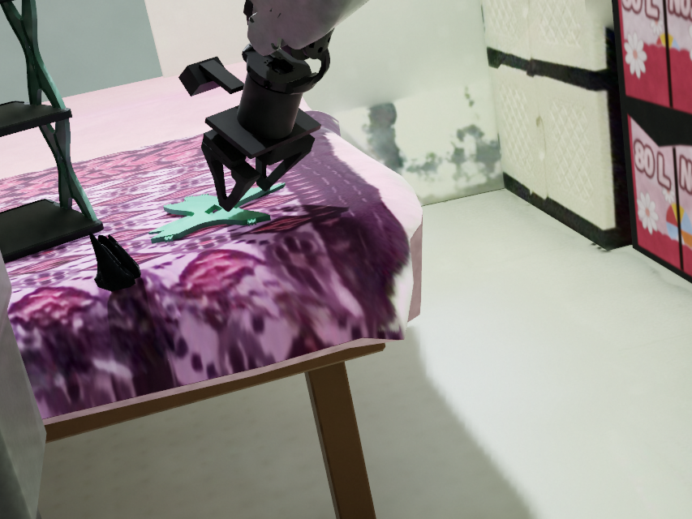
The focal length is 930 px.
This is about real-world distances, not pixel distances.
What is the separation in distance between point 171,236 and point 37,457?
32.9 centimetres

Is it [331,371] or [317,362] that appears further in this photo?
[331,371]

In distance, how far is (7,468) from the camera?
59.7 cm

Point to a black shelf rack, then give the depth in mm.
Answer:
(47, 225), 1109 mm

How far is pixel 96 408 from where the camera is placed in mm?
901

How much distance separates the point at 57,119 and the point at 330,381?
47.8cm

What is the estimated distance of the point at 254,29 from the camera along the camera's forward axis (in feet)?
2.684

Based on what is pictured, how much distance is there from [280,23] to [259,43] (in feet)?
0.182

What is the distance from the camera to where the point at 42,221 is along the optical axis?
1.129 m

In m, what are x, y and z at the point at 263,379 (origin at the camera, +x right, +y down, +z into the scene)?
(-0.094, 0.136, 1.053)

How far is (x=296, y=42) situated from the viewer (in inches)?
30.72

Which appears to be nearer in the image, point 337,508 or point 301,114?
point 301,114

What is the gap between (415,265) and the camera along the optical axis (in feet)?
3.174

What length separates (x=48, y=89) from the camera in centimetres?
106.8

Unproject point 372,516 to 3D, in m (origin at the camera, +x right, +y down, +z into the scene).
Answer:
(0.037, 0.358, 1.296)

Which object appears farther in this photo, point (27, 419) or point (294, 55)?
point (294, 55)

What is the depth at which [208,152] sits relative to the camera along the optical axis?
918 mm

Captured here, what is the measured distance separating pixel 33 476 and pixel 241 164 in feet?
1.232
